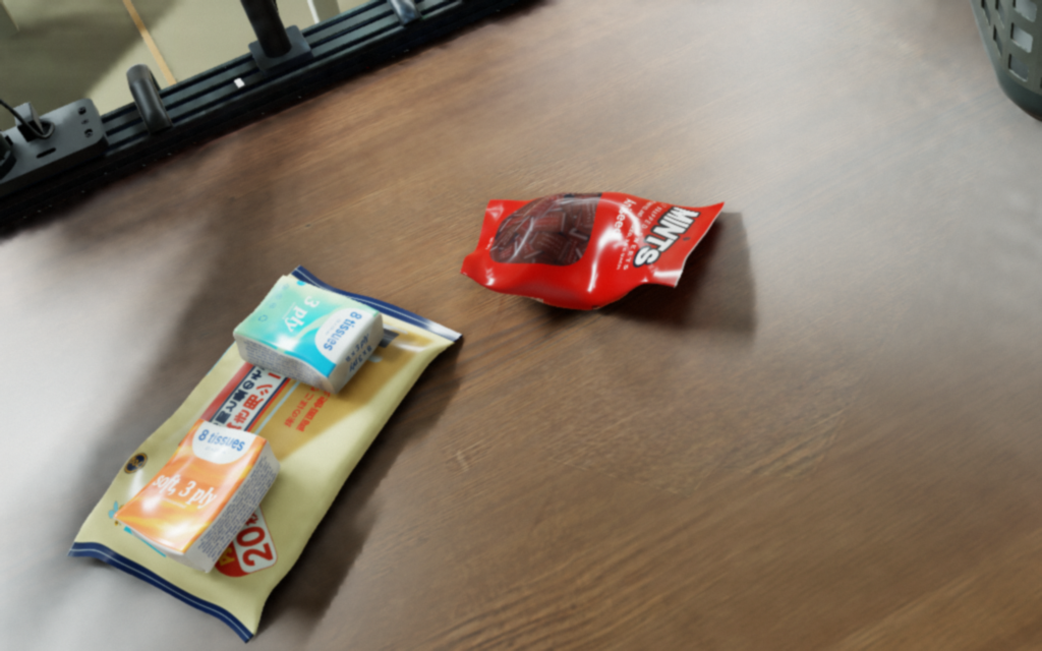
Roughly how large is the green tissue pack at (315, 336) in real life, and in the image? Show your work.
Real span ≈ 7.5 cm
Opposite edges: (251, 313), (369, 356)
Span in pixels = √((369 − 251)² + (356 − 313)²) = 126 px
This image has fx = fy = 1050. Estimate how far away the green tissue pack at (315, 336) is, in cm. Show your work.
Depth = focal length × real span / span in pixels = 1050 × 7.5 / 126 = 62.5 cm
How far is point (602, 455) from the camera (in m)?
0.57
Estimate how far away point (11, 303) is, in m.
0.76
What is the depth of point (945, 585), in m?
0.49
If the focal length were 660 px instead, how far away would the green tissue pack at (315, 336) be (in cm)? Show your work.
Depth = focal length × real span / span in pixels = 660 × 7.5 / 126 = 39.3 cm
